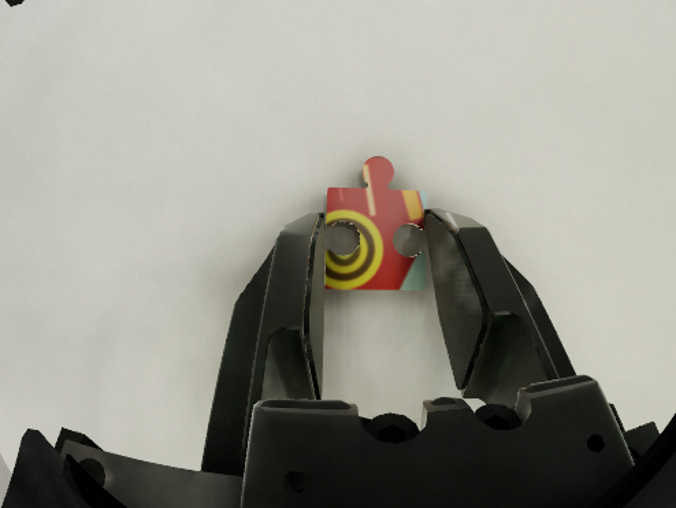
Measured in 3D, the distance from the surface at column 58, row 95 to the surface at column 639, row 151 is 24.4 centimetres.
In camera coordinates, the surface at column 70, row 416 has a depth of 11.3 centimetres.
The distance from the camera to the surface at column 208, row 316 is 11.3 centimetres.
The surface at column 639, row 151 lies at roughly 11.0 centimetres from the camera.
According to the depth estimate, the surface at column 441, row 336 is 11.0 centimetres from the camera.
